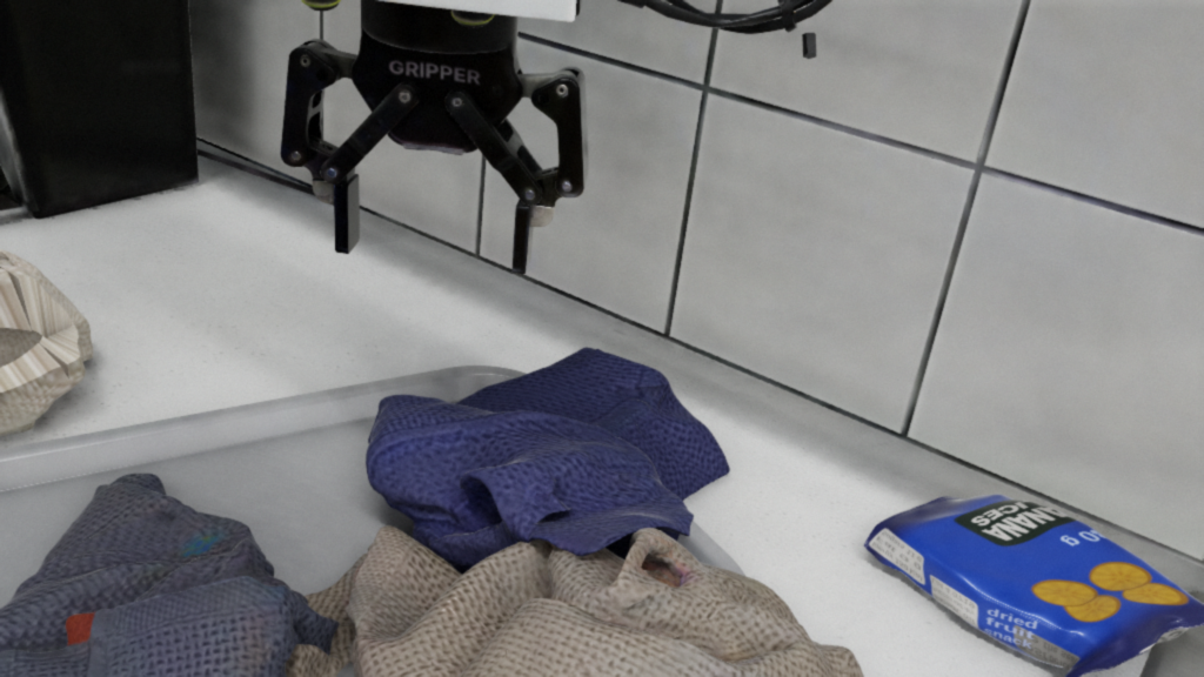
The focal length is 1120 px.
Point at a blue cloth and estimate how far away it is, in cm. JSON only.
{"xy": [611, 447], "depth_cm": 62.4}
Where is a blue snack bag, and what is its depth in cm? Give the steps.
Location: (1059, 602)
Edge pixels: (914, 507), (1151, 647)
Size in the image = √((1151 − 914)² + (647 − 507)²) = 275 px
Physical size ≈ 14.5 cm
Distance from the camera = focal length × physical size ÷ size in the image = 1120 × 14.5 ÷ 275 = 59.1 cm
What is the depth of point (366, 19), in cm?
51.4
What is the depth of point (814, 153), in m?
0.764
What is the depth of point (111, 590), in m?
0.521
